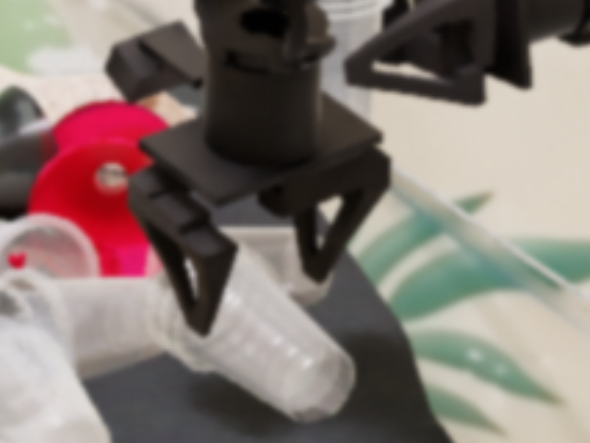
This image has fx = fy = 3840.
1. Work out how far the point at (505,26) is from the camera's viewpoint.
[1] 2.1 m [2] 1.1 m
1
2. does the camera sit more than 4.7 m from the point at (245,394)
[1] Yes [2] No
2
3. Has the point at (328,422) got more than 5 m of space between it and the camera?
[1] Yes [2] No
2
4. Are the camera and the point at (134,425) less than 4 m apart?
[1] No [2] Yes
2
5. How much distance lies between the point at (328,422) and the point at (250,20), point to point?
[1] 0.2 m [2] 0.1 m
1
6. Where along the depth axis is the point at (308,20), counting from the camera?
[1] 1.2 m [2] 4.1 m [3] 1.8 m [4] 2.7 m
3
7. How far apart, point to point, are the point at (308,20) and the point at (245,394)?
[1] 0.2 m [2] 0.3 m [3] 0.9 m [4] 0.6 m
1
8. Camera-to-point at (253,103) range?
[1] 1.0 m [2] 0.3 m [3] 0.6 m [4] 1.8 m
4
